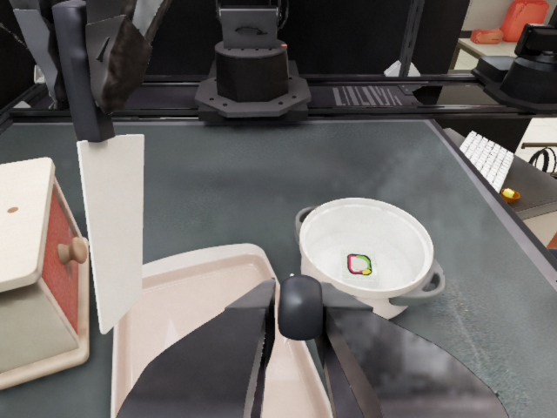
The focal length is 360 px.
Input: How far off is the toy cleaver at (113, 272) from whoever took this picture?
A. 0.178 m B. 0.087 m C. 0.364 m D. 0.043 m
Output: A
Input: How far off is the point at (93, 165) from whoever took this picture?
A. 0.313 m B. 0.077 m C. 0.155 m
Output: C
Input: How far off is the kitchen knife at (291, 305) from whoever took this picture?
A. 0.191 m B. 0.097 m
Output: B
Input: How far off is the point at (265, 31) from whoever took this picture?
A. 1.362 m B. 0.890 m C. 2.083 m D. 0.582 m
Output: D
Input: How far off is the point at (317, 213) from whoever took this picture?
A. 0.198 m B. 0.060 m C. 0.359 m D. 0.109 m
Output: C
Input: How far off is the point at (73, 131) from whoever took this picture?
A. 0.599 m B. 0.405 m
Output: A
